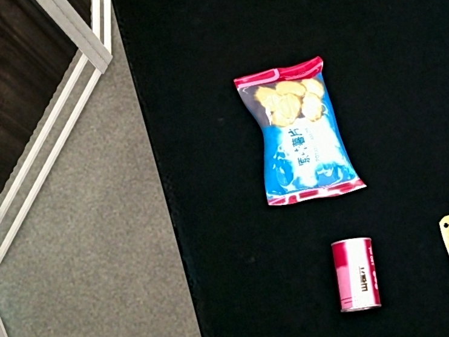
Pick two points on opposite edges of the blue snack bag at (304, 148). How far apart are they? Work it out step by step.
Actual size ≈ 19.0 cm
Edges: (281, 67), (318, 197)
Size in pixels = √((318 − 281)² + (197 − 67)²) = 135 px
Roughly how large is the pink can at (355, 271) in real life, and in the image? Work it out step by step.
Actual size ≈ 9.8 cm
Edges: (350, 238), (361, 310)
Size in pixels = √((361 − 350)² + (310 − 238)²) = 73 px
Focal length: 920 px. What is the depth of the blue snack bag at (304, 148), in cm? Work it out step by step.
Distance from the camera = focal length × actual size / size in pixels = 920 × 19.0 / 135 = 129.5 cm
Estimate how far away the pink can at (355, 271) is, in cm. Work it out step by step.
Distance from the camera = focal length × actual size / size in pixels = 920 × 9.8 / 73 = 123.5 cm
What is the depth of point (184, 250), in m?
1.26
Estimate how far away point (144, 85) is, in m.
1.31
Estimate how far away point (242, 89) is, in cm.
128.4
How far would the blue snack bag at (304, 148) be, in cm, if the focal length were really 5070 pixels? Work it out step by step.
Distance from the camera = focal length × actual size / size in pixels = 5070 × 19.0 / 135 = 713.6 cm
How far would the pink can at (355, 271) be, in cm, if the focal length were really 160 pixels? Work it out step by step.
Distance from the camera = focal length × actual size / size in pixels = 160 × 9.8 / 73 = 21.5 cm
